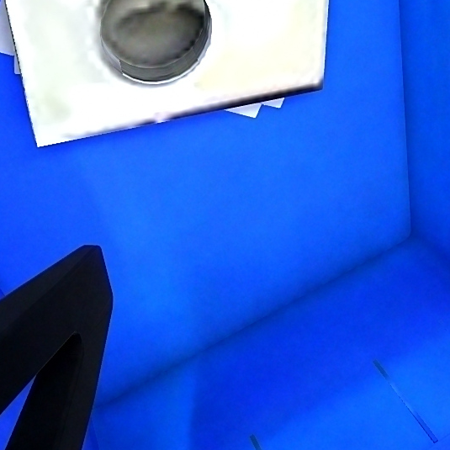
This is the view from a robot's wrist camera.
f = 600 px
In the photo, the spot at [98, 165] is found to the left of the gripper.
In the photo, the spot at [150, 302] is found to the left of the gripper.
Measured along the approach axis, the fingertips are short of the spot at [98, 165] by 20.5 centimeters.
The distance from the camera to the spot at [150, 302] is 41.2 centimeters.
